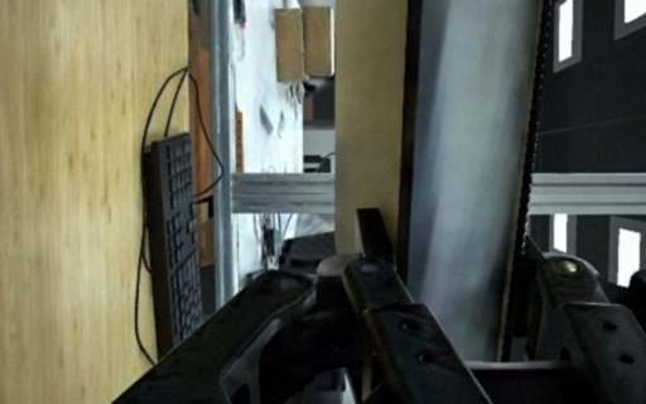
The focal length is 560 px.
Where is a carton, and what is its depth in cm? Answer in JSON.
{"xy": [316, 43], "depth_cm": 156.1}
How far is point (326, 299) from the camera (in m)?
0.12
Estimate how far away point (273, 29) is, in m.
1.52
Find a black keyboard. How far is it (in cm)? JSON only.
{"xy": [170, 153], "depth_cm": 62.8}
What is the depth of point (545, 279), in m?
0.12
